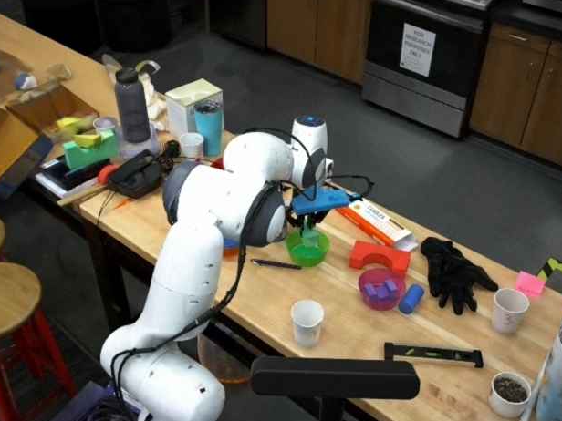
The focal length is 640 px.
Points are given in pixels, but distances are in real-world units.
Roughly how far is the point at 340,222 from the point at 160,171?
1.904 feet

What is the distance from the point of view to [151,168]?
1.97 metres

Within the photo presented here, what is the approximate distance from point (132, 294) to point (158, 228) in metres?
1.25

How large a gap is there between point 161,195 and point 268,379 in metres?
1.38

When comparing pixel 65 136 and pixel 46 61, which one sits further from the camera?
pixel 46 61

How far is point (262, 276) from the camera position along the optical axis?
1.69 m

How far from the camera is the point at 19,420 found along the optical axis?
221.0cm

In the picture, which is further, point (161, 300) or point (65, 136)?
point (65, 136)

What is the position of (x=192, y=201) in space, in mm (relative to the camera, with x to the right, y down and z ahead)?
(-146, -14, 1057)

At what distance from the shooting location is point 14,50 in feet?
9.09

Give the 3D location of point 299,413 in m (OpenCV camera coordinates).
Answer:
(0.074, 0.801, 2.519)

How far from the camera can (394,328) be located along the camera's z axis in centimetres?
154.9

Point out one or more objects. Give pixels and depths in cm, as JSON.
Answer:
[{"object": "black glove", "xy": [452, 275], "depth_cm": 164.4}, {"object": "stool", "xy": [9, 279], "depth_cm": 211.5}, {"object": "green block", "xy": [309, 239], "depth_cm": 165.7}, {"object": "dark grey water bottle", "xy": [126, 85], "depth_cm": 194.8}, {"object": "small white container", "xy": [515, 408], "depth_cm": 132.9}]

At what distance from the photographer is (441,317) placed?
1.58 m

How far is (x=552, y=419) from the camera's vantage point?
1.31 metres

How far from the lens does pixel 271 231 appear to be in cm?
105.4

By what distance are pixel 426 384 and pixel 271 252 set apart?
1.826 feet

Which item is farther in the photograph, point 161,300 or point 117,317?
point 117,317
